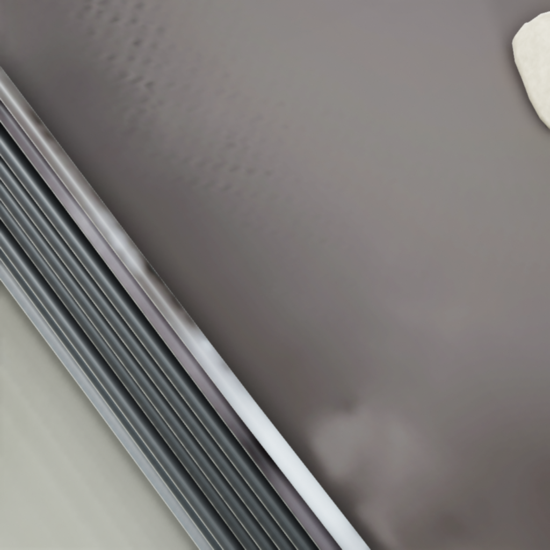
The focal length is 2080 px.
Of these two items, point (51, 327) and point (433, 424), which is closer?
point (433, 424)

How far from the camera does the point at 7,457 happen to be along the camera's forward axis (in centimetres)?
74.2

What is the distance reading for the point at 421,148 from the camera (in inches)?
29.38

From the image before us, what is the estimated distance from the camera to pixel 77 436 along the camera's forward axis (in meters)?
0.753

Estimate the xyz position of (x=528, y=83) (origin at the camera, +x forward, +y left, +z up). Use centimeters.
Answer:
(76.9, -9.4, 7.1)

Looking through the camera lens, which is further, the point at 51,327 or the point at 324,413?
the point at 51,327

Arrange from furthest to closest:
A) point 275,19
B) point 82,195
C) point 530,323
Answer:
point 275,19 → point 530,323 → point 82,195

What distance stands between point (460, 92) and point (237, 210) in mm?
107

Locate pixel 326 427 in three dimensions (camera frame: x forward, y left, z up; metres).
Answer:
(0.670, -0.017, -0.049)

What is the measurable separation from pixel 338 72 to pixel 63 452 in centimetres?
17.1

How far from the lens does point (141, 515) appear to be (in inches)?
29.16

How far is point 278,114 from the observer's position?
0.741 metres

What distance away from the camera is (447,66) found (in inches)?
30.37

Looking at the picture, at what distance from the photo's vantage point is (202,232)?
70.4 cm

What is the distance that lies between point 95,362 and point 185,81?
0.353 feet

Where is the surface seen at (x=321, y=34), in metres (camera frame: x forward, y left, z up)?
(0.767, -0.017, 0.089)

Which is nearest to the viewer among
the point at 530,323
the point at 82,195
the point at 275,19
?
the point at 82,195

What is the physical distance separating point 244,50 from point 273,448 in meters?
0.184

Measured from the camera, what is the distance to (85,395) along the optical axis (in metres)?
0.764

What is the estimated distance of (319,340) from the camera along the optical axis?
689 millimetres

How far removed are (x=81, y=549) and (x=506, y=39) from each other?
24.9 centimetres
